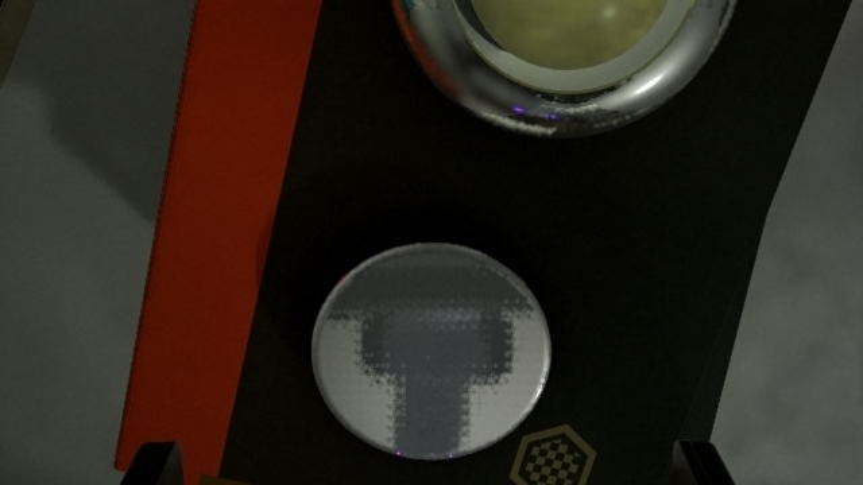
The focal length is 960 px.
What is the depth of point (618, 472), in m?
0.282
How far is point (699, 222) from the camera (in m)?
0.256
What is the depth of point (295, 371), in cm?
27.0
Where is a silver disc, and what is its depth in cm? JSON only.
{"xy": [469, 317], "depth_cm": 24.8}
